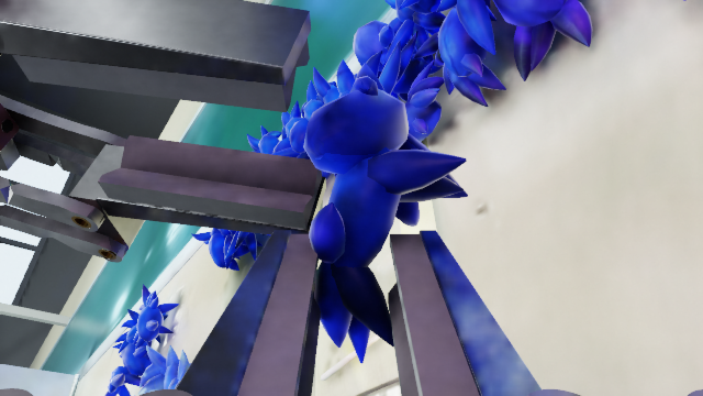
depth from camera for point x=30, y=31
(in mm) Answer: In camera coordinates, point x=30, y=31 has a depth of 95 mm.
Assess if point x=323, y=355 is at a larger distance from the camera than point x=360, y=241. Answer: yes
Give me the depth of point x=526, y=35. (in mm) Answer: The camera is separated from point x=526, y=35 by 224 mm.
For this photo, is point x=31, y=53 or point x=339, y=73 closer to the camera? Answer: In the depth comparison of point x=31, y=53 and point x=339, y=73, the closer one is point x=31, y=53.
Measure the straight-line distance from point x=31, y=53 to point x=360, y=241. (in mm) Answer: The Euclidean distance from point x=31, y=53 to point x=360, y=241 measures 81 mm.
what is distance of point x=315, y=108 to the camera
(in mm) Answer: Point x=315, y=108 appears at a camera distance of 342 mm.
